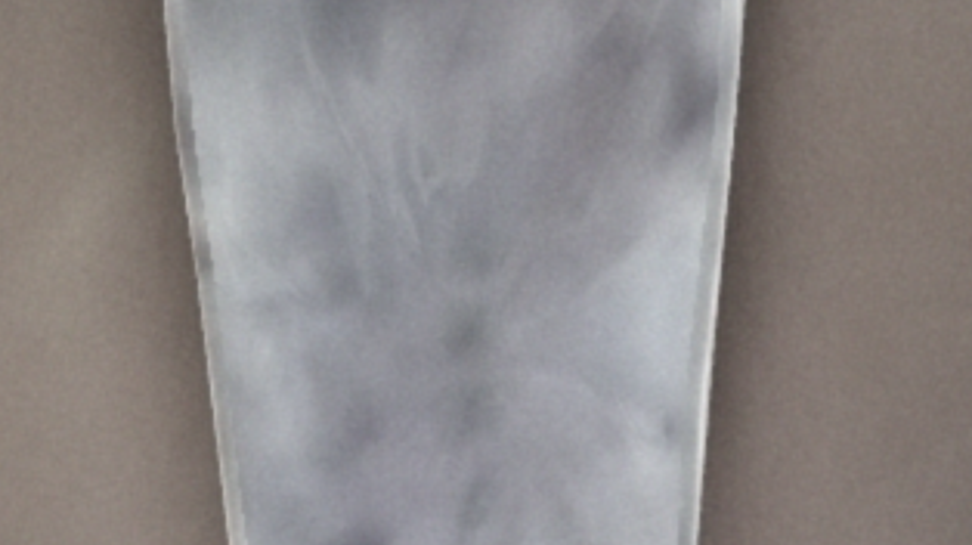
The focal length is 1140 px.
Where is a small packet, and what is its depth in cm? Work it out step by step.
Position in the image: (369, 264)
Endpoints: (204, 339), (717, 294)
Span in the image = √((717 - 204)² + (339 - 294)²) = 515 px
True span ≈ 5.2 cm
Depth = focal length × true span / span in the image = 1140 × 5.2 / 515 = 11.5 cm
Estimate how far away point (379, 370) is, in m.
0.117
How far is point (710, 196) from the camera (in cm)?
11.3
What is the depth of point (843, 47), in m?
0.128
